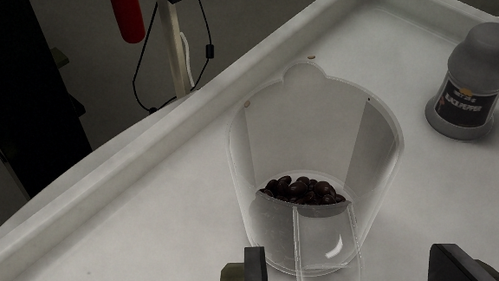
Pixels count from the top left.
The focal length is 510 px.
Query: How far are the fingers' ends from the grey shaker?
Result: 7.7 inches.
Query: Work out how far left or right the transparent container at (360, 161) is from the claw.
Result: Right 1.3 inches.
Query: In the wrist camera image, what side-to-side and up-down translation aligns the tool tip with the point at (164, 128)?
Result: Left 3.3 inches, then up 0.7 inches.
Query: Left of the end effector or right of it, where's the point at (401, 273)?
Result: Right.
